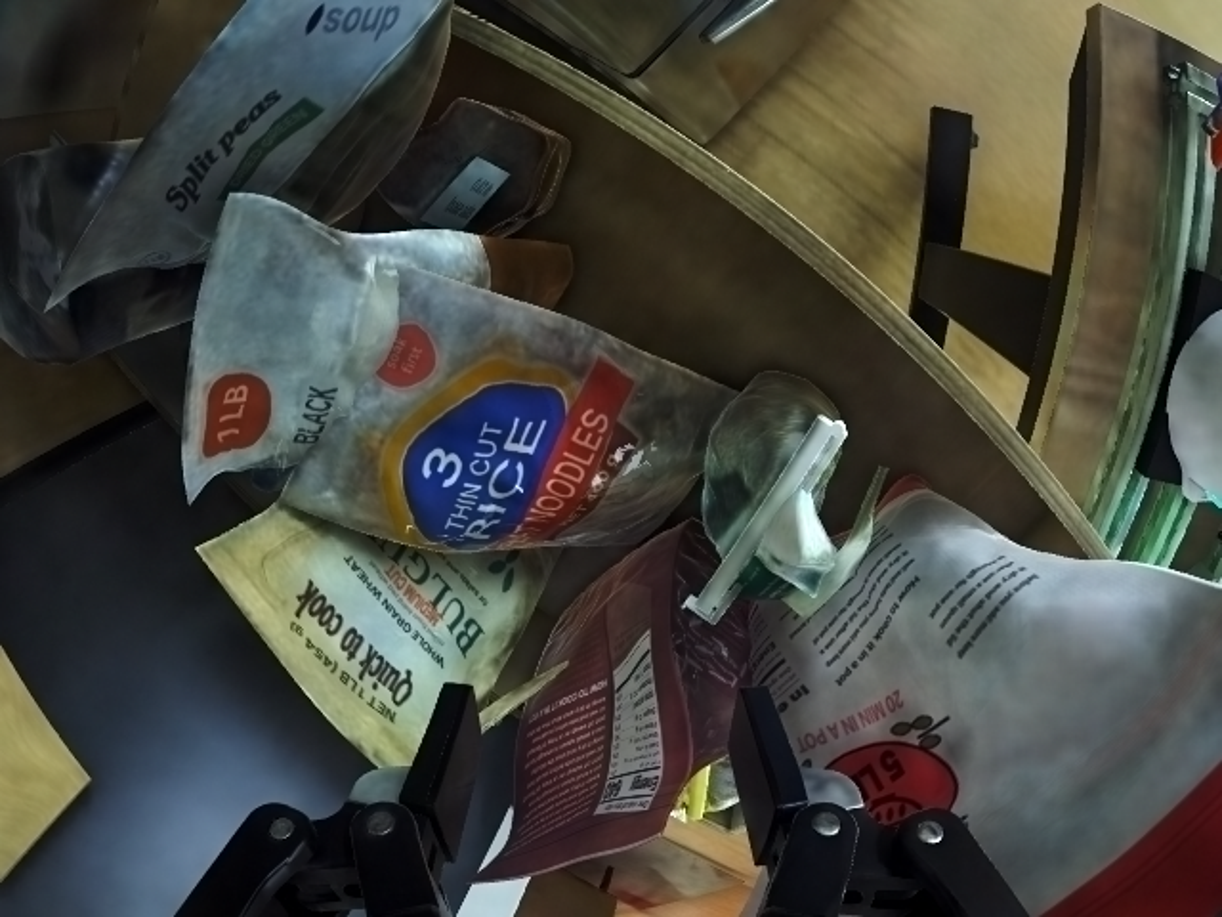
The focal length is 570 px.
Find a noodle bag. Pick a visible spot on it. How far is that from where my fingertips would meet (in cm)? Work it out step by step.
Where the fingertips would meet: at (606, 703), depth ~ 12.8 cm
Noodle bag: at (443, 417), depth ~ 23.0 cm
Ahead = object depth - fingertip depth = 23.0 - 12.8 = 10.2 cm
Right of the fingertips ~ -6.9 cm
Down from the fingertips ~ -7.6 cm
Straight-line distance = sqrt(ahead**2 + right**2 + down**2) = sqrt(10.2**2 + (-6.9)**2 + (-7.6)**2) = 14.5 cm
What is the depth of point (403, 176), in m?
0.25
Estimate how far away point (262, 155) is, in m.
0.13
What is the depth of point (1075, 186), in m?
0.32
